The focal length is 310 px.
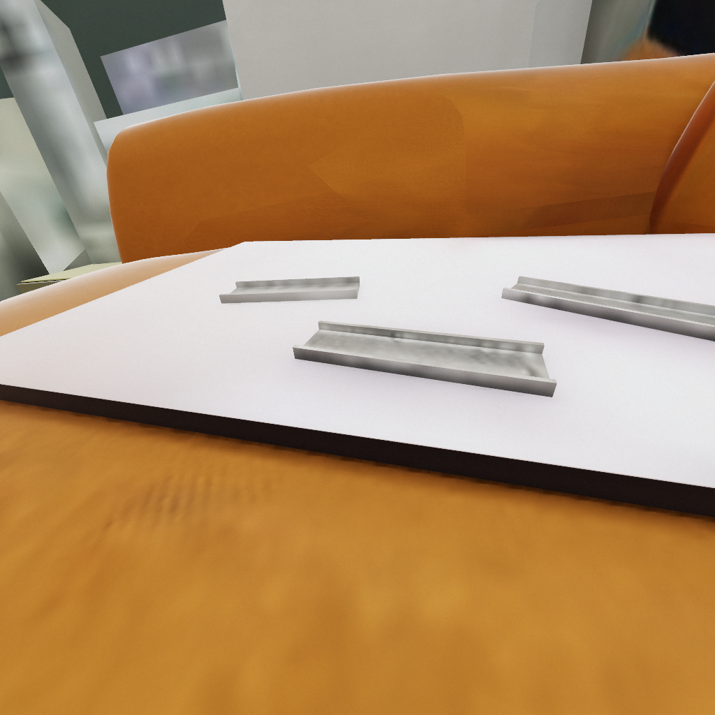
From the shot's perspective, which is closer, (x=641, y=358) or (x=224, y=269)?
(x=641, y=358)

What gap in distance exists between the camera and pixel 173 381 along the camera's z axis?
78mm

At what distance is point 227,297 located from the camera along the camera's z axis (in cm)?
12.3

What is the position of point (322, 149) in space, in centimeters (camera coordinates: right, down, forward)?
(-3.3, -19.3, 28.5)

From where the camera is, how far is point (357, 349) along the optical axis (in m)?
0.083

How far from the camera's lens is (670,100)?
25.2 centimetres

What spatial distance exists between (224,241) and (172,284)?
179mm

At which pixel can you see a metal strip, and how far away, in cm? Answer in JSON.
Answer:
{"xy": [635, 313], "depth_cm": 8.5}

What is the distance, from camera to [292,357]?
3.34 inches

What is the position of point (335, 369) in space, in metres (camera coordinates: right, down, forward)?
(-0.006, 0.003, 0.078)

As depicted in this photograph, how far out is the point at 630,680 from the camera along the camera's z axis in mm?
35

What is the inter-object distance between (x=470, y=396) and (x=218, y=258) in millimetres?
188

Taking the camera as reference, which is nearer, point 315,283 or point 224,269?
point 315,283

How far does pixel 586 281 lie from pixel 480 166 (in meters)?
0.200

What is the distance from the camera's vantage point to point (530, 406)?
0.062 metres

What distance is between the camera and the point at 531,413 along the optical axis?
0.197ft

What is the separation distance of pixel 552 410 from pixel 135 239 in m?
0.402
